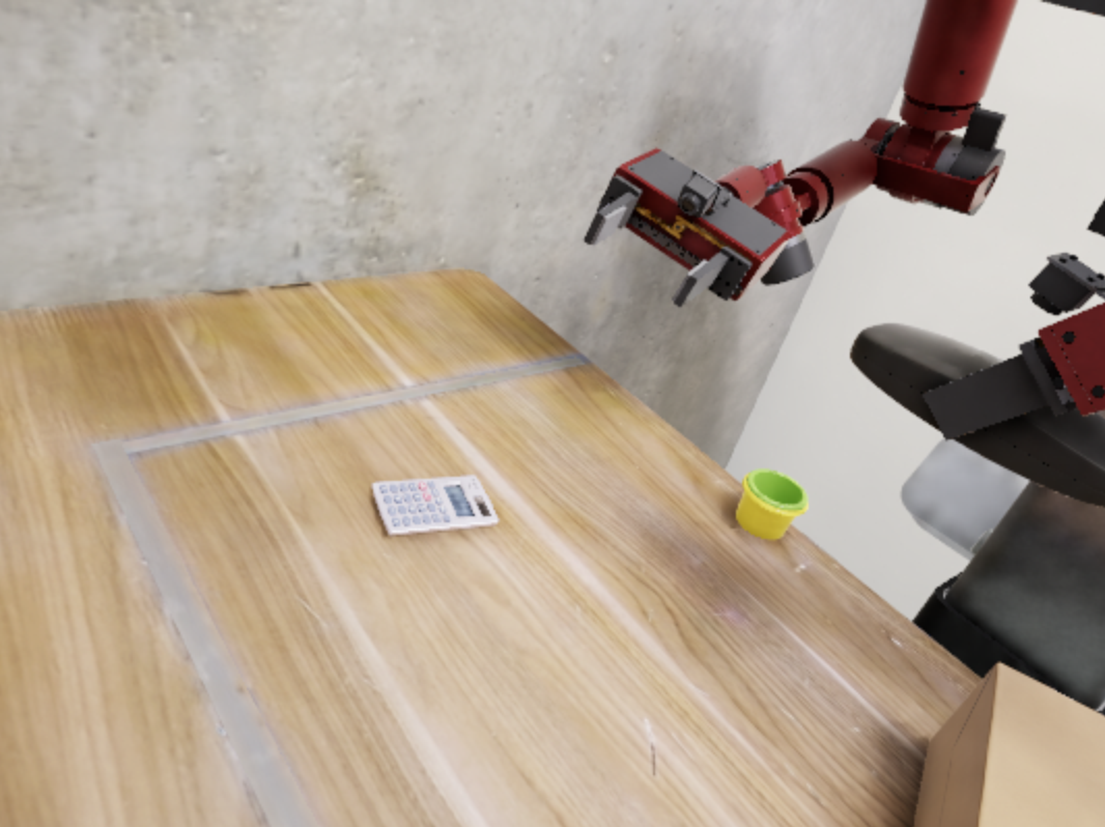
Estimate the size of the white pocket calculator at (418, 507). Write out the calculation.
Real size: about 8.7 cm
Opposite edges: (379, 510), (491, 502)
Apparent size = sqrt((491 - 379)^2 + (510 - 502)^2) = 112 px
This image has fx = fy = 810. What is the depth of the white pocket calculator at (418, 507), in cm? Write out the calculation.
Depth = focal length * real size / apparent size = 810 * 8.7 / 112 = 62.9 cm
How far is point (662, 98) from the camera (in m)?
1.025
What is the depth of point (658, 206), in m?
0.692
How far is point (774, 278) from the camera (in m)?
0.851
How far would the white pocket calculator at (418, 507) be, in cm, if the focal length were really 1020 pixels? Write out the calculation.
Depth = focal length * real size / apparent size = 1020 * 8.7 / 112 = 79.2 cm
